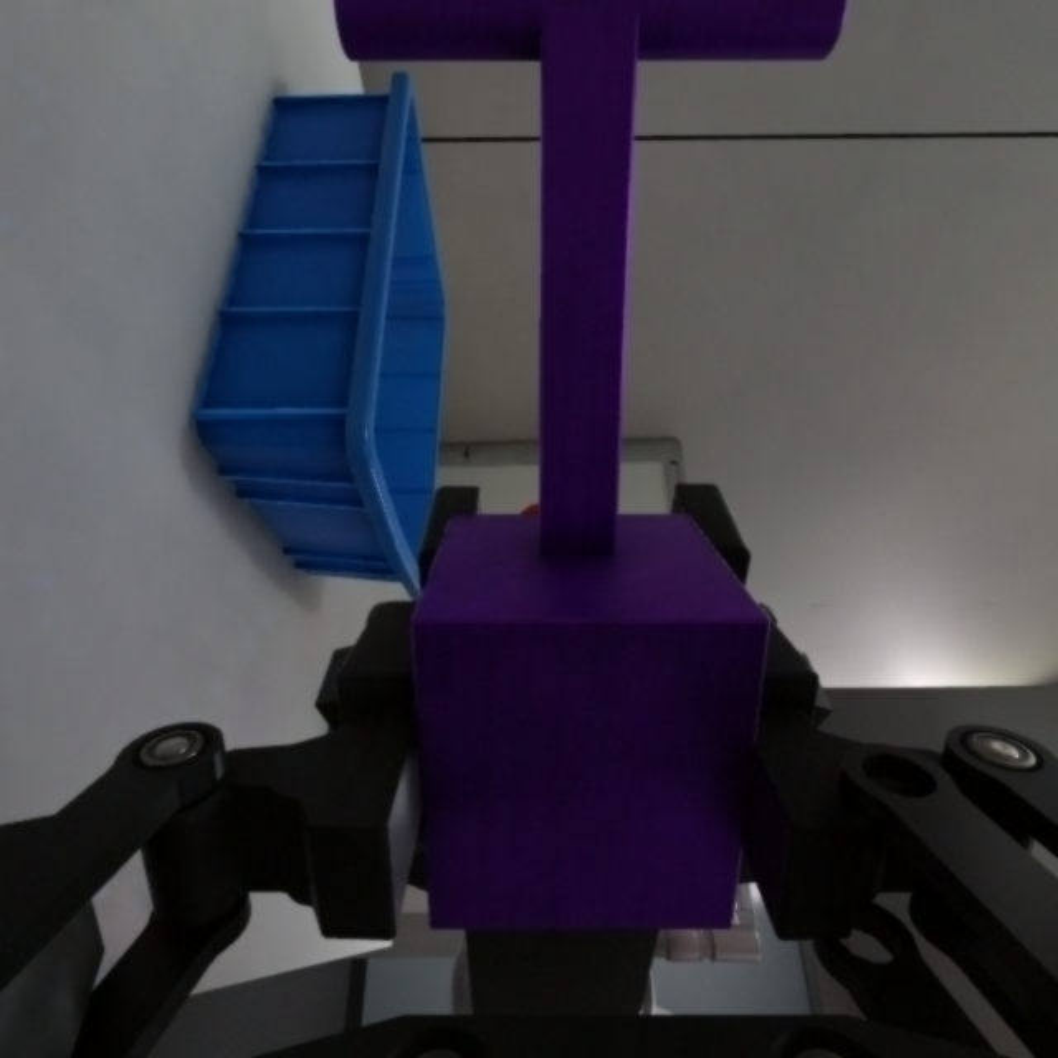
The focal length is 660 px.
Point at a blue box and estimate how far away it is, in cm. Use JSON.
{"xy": [316, 427], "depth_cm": 25.9}
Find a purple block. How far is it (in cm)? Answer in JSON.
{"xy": [582, 680], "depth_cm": 5.7}
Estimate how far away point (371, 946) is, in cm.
55.9
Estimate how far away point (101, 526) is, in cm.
20.6
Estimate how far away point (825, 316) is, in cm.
77.5
